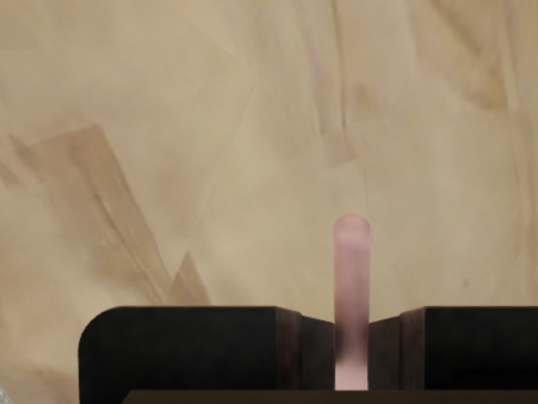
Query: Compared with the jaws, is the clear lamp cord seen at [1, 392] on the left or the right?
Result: left
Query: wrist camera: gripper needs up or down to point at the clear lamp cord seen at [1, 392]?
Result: down
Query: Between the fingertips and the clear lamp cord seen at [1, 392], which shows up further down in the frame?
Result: the clear lamp cord seen at [1, 392]
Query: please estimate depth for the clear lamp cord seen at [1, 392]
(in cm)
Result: 31.1
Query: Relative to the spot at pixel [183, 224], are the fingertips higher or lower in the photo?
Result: lower
